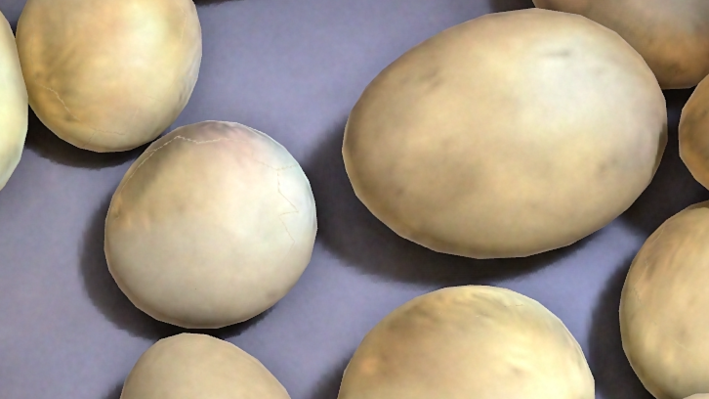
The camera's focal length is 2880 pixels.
the point at 269,141 distance from lens: 45.6 centimeters
the point at 250,38 camera depth: 48.5 centimeters
viewer distance to the point at 691,398: 42.6 centimeters
